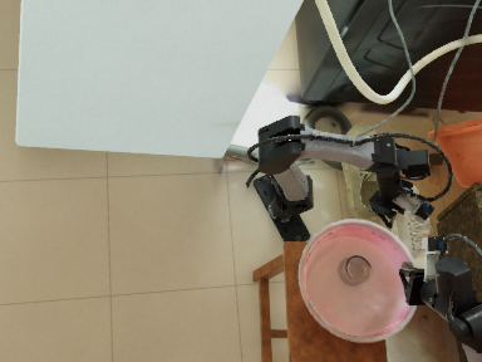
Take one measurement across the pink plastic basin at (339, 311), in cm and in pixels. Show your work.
Real size ≈ 27.3 cm
Opposite edges: (357, 218), (357, 343)
Size in pixels = 343 - 218 = 125 px
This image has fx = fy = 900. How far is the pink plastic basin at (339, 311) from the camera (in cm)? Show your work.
Depth = focal length × real size / size in pixels = 900 × 27.3 / 125 = 196.6 cm
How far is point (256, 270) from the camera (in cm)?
219.9
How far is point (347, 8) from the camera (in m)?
2.058
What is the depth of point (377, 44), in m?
2.168
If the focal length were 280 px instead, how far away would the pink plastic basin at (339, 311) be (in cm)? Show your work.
Depth = focal length × real size / size in pixels = 280 × 27.3 / 125 = 61.2 cm
